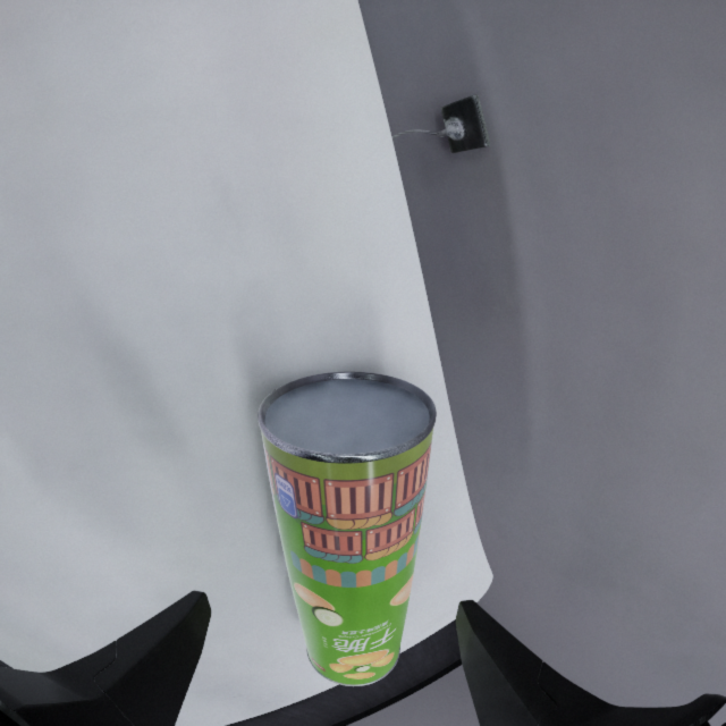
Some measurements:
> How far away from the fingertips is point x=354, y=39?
~225 mm.
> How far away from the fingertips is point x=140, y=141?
~178 mm.
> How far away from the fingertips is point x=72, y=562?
~164 mm.
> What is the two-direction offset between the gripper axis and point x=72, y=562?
154 mm left, 42 mm down.
